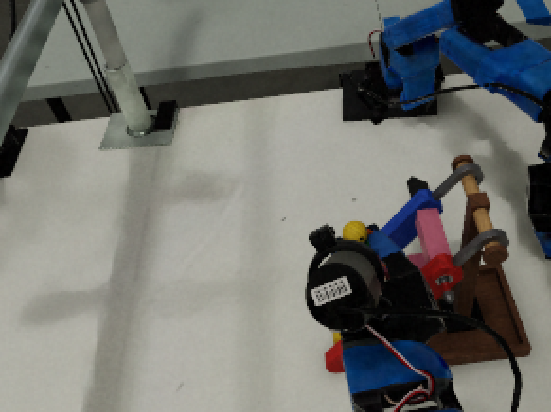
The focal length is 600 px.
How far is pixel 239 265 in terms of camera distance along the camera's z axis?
2.173 feet

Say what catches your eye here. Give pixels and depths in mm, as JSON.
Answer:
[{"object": "blue bar", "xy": [406, 222], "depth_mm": 509}]

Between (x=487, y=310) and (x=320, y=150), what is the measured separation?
305 millimetres

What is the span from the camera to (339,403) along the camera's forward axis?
0.530 metres

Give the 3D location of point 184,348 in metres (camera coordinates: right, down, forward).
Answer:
(-0.091, 0.144, 0.598)

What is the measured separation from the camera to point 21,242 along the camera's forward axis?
2.431ft

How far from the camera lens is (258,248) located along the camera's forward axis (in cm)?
67.5

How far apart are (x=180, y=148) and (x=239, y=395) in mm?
381

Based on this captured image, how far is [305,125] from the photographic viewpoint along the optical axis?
2.665ft

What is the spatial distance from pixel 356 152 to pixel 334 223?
0.122 m

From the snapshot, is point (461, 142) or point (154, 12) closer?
point (461, 142)

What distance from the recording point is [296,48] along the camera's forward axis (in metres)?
0.944

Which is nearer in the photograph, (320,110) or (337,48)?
(320,110)

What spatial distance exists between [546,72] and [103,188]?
1.754 feet

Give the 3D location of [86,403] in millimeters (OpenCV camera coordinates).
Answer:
(-183, 191, 572)

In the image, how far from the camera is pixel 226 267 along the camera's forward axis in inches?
26.12

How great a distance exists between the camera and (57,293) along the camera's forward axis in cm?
67.5

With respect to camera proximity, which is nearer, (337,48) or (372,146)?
(372,146)
